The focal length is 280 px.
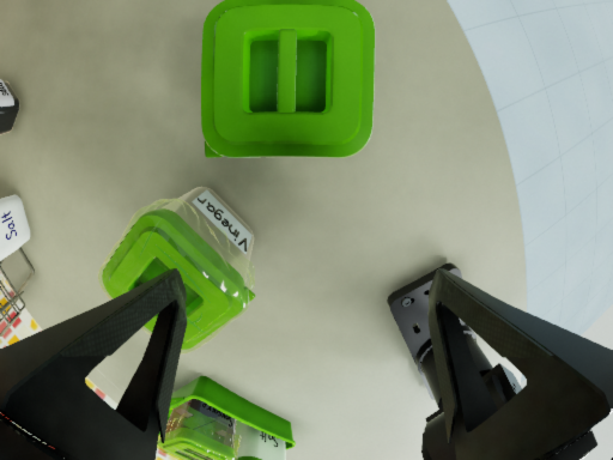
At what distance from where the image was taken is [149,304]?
0.07 m

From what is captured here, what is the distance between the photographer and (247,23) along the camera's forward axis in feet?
0.28

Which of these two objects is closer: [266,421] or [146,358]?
[146,358]

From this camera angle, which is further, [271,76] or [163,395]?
[271,76]

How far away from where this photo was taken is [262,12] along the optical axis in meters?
0.08

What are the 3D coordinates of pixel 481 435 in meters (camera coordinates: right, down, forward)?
(0.051, 0.060, 0.053)

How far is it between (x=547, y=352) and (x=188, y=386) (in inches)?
13.42

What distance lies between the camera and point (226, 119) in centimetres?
10.0

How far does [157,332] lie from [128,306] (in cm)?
2.7

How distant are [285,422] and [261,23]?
0.40m

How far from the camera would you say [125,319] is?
0.199ft

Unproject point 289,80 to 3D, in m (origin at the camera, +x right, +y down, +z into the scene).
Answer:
(-0.007, -0.057, 0.095)

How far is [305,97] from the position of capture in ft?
0.36

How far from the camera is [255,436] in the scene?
0.857ft

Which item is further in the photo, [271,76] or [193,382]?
[193,382]

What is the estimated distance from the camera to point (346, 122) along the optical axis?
102 millimetres

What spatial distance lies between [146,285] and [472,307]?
10.0cm
